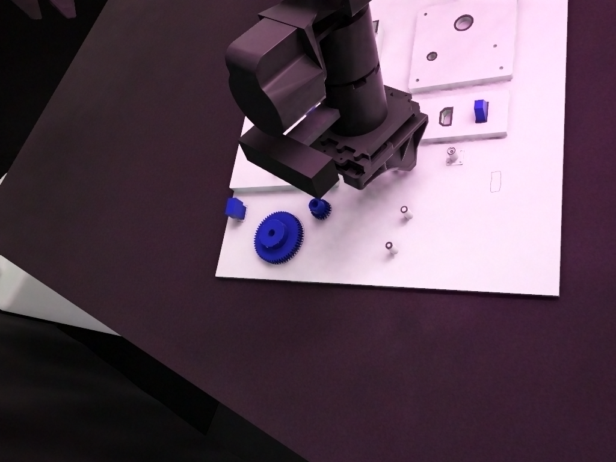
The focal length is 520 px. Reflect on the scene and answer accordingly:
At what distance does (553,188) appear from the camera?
48.8 cm

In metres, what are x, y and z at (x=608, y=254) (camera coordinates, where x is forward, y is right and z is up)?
(0.453, 0.260, -0.020)

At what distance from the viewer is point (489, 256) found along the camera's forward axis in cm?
49.5

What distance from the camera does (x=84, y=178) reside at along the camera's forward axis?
0.86m

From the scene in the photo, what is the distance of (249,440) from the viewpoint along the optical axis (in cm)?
138.5

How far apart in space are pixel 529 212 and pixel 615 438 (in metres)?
0.20

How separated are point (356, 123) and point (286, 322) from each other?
24.7cm

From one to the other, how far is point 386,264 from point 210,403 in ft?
3.60

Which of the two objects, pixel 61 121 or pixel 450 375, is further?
pixel 61 121

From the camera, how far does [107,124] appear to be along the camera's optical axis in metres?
0.88

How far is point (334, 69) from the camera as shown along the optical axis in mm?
407

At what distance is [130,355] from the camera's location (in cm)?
168.1

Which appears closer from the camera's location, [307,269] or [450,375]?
[450,375]

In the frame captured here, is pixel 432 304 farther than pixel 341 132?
Yes

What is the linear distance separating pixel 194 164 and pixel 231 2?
0.28 meters

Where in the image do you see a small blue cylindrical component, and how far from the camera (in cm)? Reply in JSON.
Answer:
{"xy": [320, 206], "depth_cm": 58.3}

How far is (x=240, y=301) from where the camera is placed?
624mm

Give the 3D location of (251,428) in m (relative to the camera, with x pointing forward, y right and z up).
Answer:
(1.394, -0.151, -0.526)
